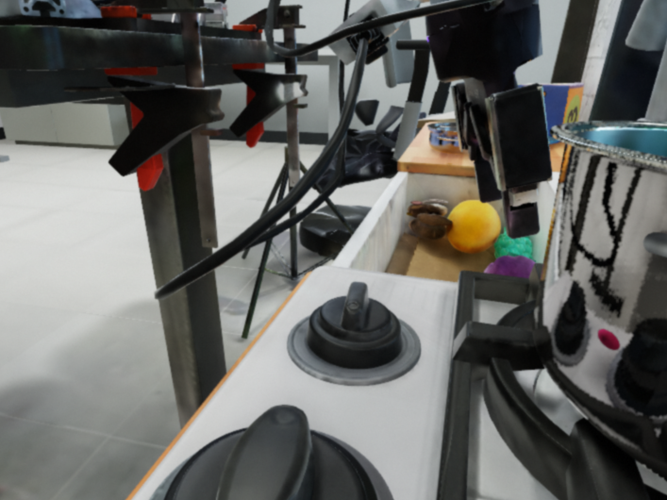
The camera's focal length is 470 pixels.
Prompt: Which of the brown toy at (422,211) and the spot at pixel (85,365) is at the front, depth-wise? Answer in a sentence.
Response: The brown toy at (422,211) sits closer.

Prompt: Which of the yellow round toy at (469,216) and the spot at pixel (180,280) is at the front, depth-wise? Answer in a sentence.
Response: The spot at pixel (180,280) sits closer.

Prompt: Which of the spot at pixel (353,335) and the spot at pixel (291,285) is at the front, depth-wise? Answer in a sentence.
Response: The spot at pixel (353,335) sits closer.

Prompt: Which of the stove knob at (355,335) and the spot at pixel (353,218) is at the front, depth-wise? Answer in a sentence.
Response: The stove knob at (355,335) sits closer.

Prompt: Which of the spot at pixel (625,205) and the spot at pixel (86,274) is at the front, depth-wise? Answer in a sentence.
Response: The spot at pixel (625,205) sits closer.

